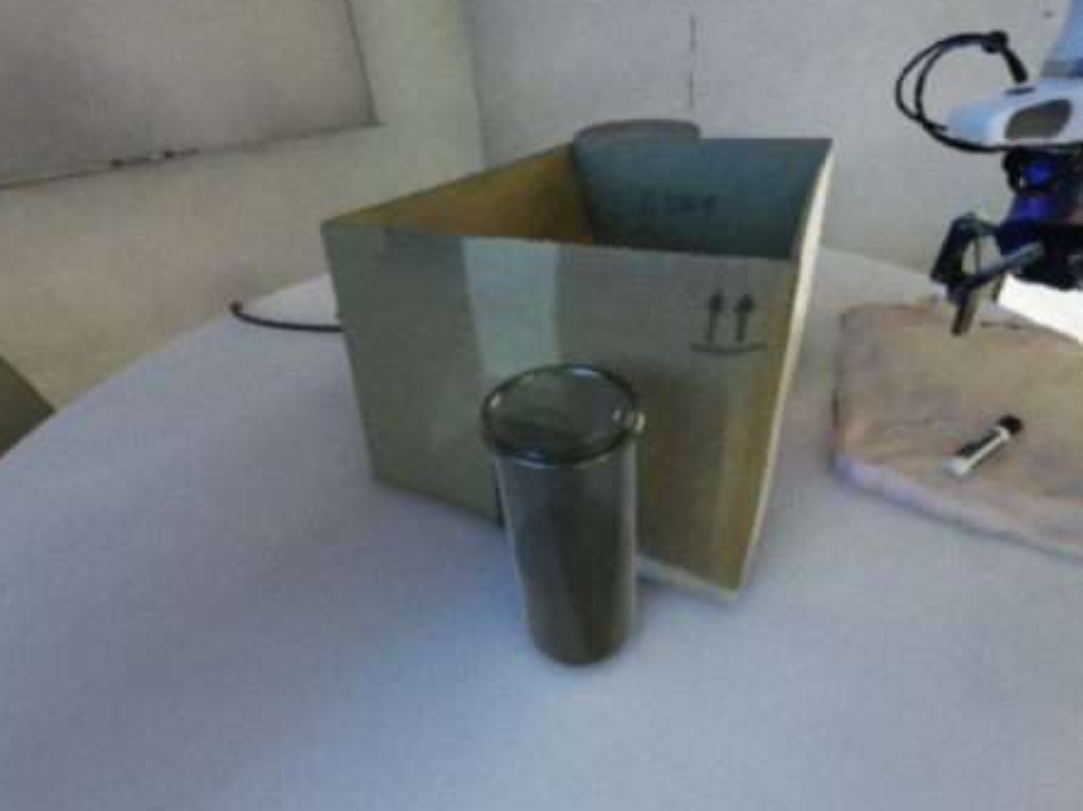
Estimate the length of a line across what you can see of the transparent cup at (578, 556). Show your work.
Real span ≈ 7.4 cm
Endpoints: (514, 563), (633, 552)
Span in the image = √((633 - 514)² + (563 - 552)²) = 120 px
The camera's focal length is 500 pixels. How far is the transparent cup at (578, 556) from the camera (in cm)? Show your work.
Depth = focal length · real span / span in the image = 500 · 7.4 / 120 = 30.8 cm
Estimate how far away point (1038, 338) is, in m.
0.627
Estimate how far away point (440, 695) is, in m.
0.332
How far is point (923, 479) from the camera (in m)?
0.436
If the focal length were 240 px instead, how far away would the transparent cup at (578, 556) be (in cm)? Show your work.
Depth = focal length · real span / span in the image = 240 · 7.4 / 120 = 14.8 cm
